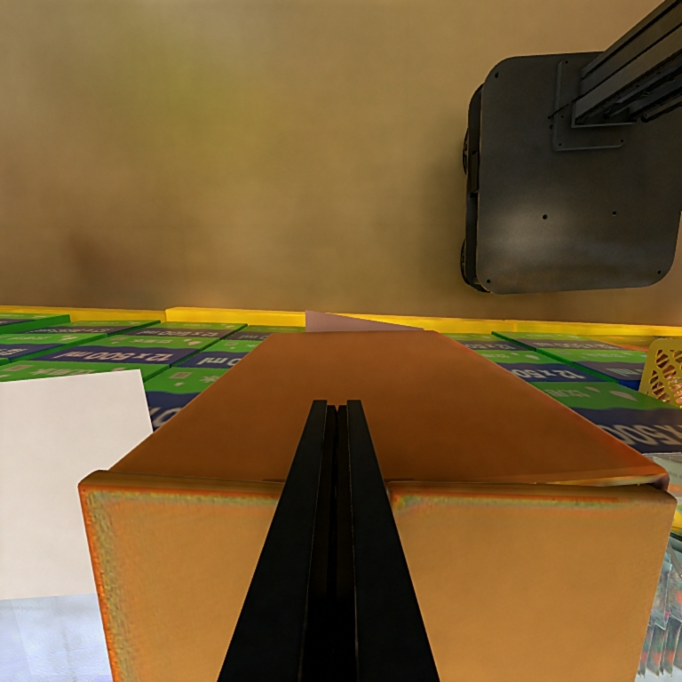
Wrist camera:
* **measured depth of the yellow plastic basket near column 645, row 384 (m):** 0.617
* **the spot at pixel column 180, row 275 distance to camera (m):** 1.214
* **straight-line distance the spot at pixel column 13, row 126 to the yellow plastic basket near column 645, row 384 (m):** 1.946
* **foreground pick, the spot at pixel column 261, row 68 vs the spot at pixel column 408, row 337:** spot at pixel column 408, row 337
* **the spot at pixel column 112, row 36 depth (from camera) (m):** 1.057
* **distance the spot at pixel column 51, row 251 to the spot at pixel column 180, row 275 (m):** 0.476
